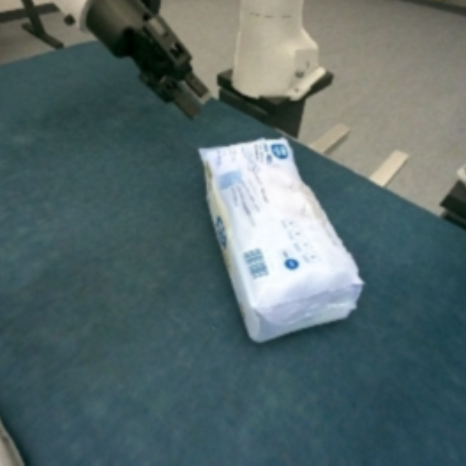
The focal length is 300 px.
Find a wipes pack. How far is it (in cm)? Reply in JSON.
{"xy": [286, 256], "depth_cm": 26.6}
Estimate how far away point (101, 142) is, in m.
0.519
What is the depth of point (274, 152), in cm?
36.4
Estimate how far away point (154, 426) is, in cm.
26.1
